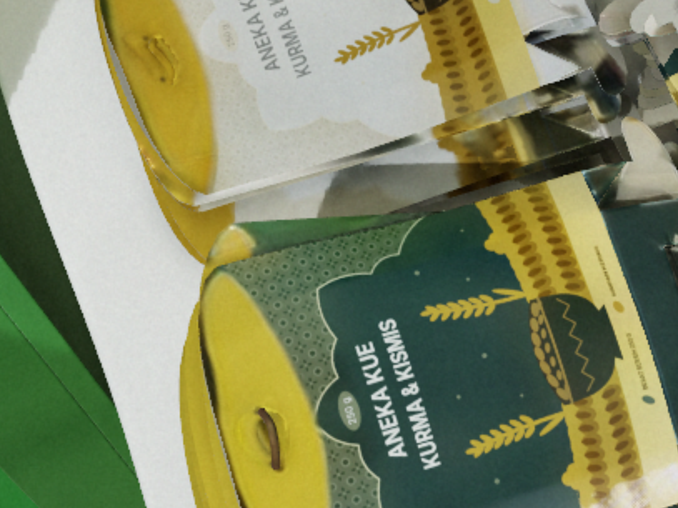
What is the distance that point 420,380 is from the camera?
1.254 meters

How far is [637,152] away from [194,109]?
0.717ft

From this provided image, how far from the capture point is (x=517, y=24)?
1379 millimetres

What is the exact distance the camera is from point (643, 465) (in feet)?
4.090

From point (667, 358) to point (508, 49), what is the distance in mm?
194

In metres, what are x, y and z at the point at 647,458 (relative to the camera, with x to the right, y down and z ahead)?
(0.130, 0.087, 1.247)

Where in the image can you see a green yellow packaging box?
(485, 437)

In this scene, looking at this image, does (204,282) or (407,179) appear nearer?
(204,282)

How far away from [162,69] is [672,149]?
0.811ft

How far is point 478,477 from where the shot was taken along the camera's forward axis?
124.3 centimetres

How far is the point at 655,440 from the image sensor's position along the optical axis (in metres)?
1.249

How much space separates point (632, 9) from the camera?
1352 mm

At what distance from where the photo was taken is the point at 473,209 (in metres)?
1.279

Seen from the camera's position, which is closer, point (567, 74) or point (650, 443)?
point (650, 443)

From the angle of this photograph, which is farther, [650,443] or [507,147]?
[507,147]

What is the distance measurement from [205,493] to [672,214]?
0.777 ft

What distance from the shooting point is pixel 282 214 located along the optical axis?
1392 millimetres

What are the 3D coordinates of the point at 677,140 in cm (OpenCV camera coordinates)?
(16.1, -5.4, 139.8)
